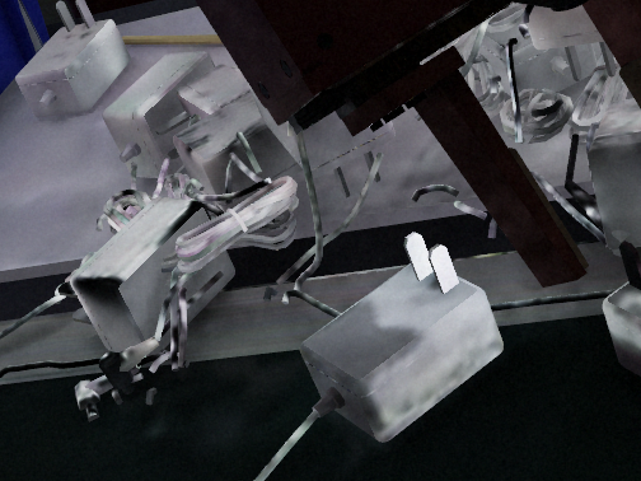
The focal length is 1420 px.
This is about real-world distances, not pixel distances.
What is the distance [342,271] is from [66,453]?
0.12 metres

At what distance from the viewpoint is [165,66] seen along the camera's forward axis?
2.091ft

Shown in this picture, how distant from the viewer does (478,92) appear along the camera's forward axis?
0.60m

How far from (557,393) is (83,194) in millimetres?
294

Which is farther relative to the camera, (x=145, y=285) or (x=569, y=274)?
(x=145, y=285)

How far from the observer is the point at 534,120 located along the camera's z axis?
493 millimetres

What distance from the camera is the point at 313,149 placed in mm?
497

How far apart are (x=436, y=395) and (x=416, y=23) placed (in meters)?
0.12

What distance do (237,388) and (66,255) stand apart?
0.503ft

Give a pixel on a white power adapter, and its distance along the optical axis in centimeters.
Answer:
[394, 344], 42.8 centimeters

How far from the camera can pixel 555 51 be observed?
56.1 centimetres

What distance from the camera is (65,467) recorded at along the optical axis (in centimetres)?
48.0

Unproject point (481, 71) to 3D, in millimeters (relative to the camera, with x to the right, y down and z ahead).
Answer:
(66, -69, 581)

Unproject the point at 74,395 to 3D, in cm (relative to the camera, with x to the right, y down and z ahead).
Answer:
(-8.9, 5.6, 51.4)

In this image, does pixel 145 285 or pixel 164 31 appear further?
pixel 164 31

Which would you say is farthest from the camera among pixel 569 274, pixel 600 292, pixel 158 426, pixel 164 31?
pixel 164 31

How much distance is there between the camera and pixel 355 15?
1.214ft

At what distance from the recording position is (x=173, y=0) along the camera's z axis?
2.705 feet
